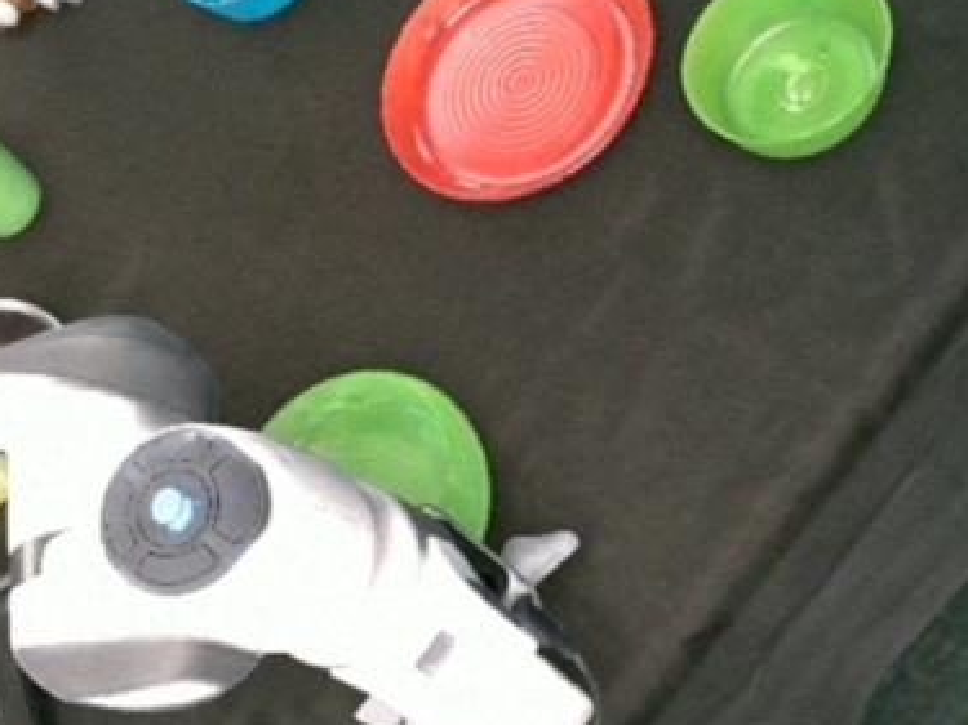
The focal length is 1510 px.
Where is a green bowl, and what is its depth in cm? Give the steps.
Location: (793, 42)
Opposite edges: (684, 58), (887, 58)
Span in pixels = 887 - 684 = 203 px
Physical span ~ 11.3 cm
Depth = focal length * physical span / span in pixels = 1510 * 11.3 / 203 = 84.1 cm
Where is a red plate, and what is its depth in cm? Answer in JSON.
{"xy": [564, 78], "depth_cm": 97.9}
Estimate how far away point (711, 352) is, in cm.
87.9
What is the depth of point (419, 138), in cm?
102.2
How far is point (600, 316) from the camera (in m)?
0.921
